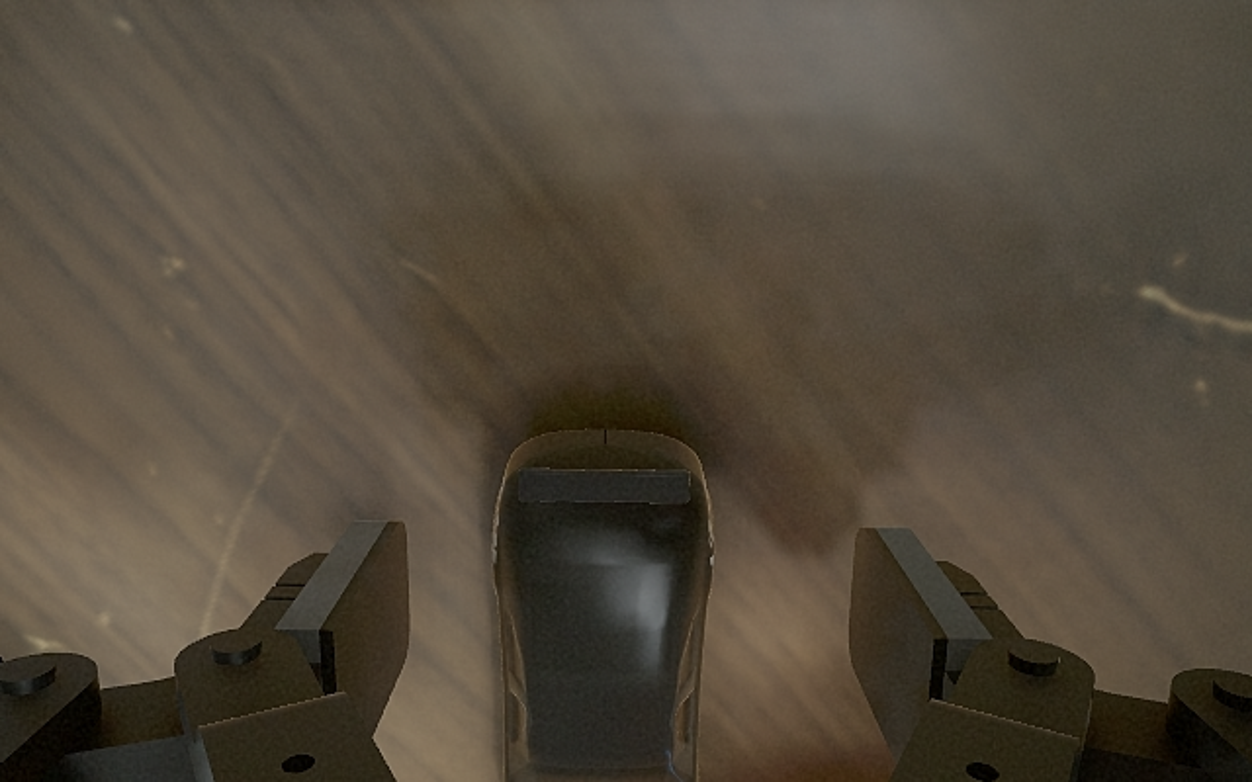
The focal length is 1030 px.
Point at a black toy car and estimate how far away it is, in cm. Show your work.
Pixel: (566, 583)
Edge pixels: (499, 606), (707, 606)
Size in the image = 707 - 499 = 208 px
Physical size ≈ 3.2 cm
Depth = focal length × physical size / size in the image = 1030 × 3.2 / 208 = 15.8 cm
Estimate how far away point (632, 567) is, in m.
0.148
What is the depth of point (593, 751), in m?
0.156
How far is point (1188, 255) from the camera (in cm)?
15.3
